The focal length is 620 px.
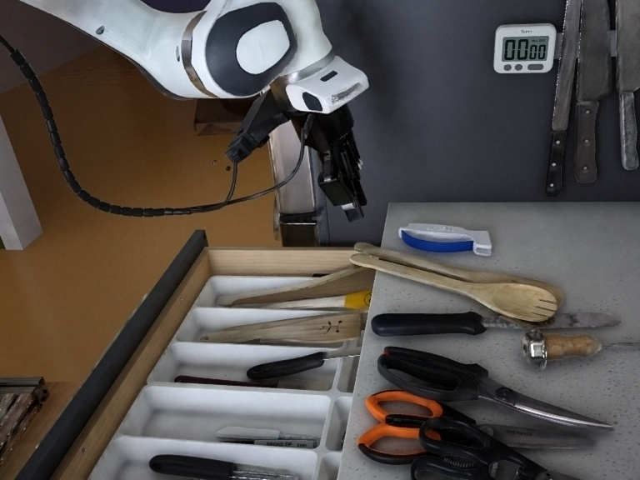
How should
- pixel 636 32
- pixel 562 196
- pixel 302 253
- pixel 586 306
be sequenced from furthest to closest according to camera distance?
pixel 302 253 → pixel 562 196 → pixel 636 32 → pixel 586 306

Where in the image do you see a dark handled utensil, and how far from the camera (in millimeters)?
(301, 364), 907 millimeters

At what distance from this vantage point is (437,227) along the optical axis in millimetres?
939

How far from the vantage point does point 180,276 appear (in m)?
1.055

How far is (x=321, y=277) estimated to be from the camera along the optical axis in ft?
3.545

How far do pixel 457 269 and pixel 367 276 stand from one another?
21.3 centimetres

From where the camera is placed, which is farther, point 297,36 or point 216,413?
point 216,413

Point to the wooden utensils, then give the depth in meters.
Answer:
(512, 298), 0.775 meters

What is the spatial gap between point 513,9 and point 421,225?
1.105ft

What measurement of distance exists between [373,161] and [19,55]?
598 millimetres

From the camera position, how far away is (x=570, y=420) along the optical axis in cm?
59.2

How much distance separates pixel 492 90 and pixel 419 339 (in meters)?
0.427

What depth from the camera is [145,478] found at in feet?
2.602

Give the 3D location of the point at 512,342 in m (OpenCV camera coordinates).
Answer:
(0.225, 0.120, 0.720)

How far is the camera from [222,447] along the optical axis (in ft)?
2.552

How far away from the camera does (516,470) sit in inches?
22.30

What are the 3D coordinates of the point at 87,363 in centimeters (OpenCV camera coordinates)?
(-83.6, 44.4, 221.5)

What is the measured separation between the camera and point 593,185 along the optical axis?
985 mm

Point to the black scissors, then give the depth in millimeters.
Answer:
[439, 447], 569 millimeters

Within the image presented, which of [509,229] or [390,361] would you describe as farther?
[509,229]
